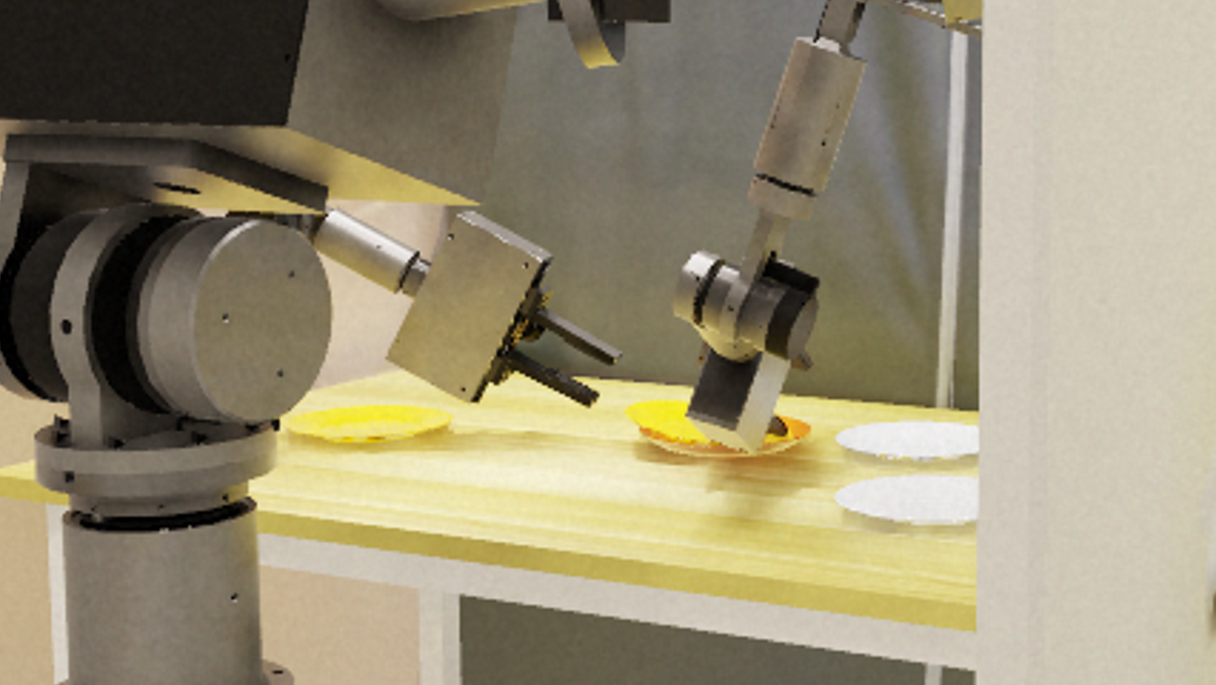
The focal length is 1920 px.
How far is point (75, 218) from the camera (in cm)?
103.3
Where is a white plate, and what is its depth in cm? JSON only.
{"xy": [951, 443], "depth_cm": 166.5}
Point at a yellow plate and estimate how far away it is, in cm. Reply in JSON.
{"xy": [418, 418], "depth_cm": 174.5}
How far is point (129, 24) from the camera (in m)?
0.970
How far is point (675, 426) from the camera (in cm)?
165.5
